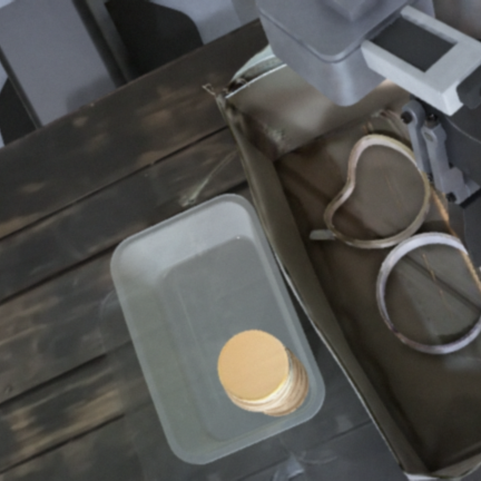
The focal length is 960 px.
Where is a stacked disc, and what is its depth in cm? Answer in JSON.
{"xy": [262, 375], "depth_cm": 62.8}
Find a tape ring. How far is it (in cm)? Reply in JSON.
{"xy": [415, 243], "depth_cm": 71.4}
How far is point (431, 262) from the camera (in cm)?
71.9
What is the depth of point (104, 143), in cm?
80.9
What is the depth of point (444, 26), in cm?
27.5
